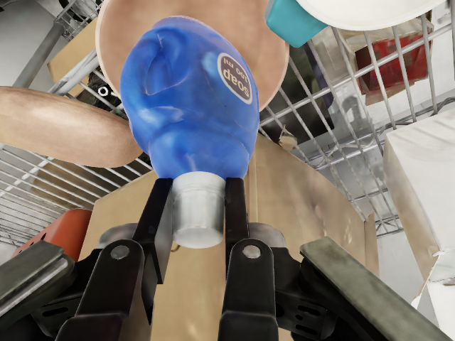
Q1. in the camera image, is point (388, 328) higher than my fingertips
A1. No.

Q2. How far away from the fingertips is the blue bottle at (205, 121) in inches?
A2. Roughly 1.3 inches.

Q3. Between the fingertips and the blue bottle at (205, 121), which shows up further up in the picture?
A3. The blue bottle at (205, 121).

